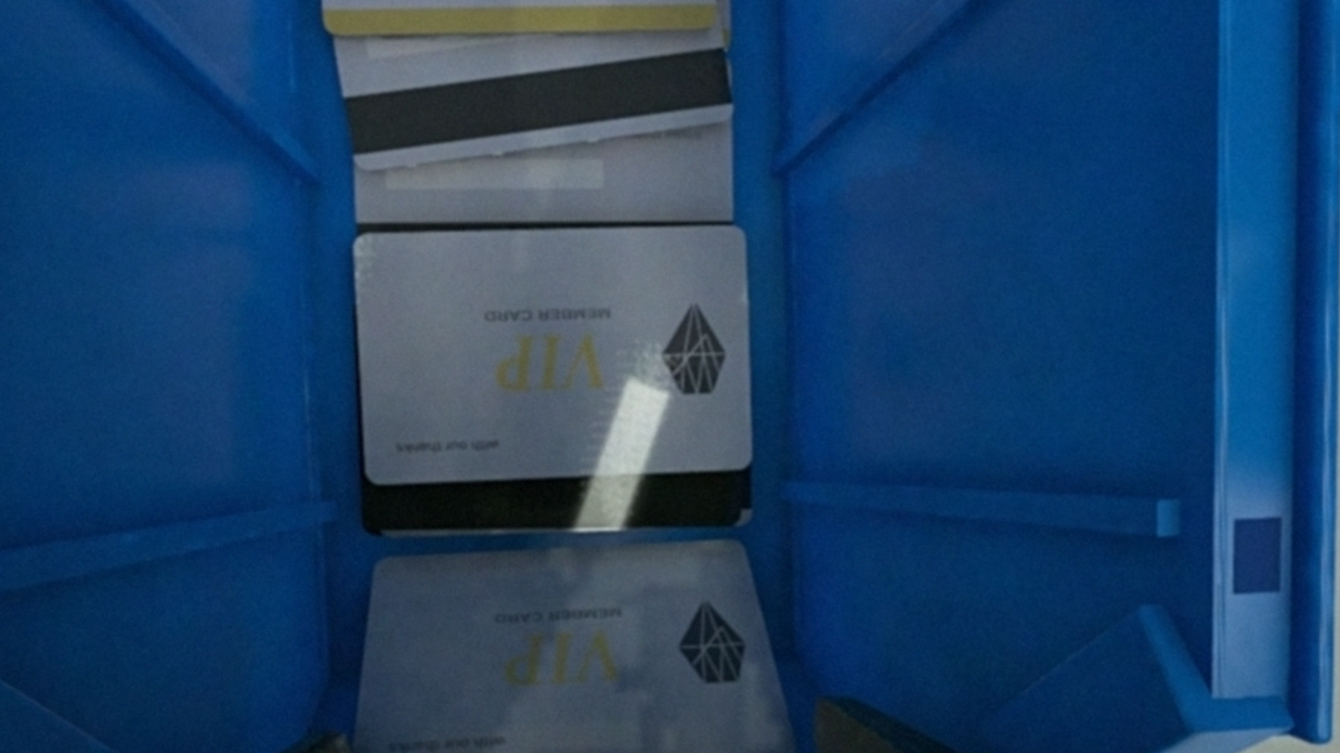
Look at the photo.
how wide would u say the card at (639,346) is
[centimetres] Answer: Width-wise, the card at (639,346) comes in at 5.4 cm.
Give the depth of the card at (639,346) relative to the camera. [centimetres] Answer: From the look of it, the card at (639,346) is 17.8 cm from the camera.
how big is the card at (639,346) lengthwise
[centimetres] Answer: In the real world, the longest dimension of the card at (639,346) is about 8.6 cm.
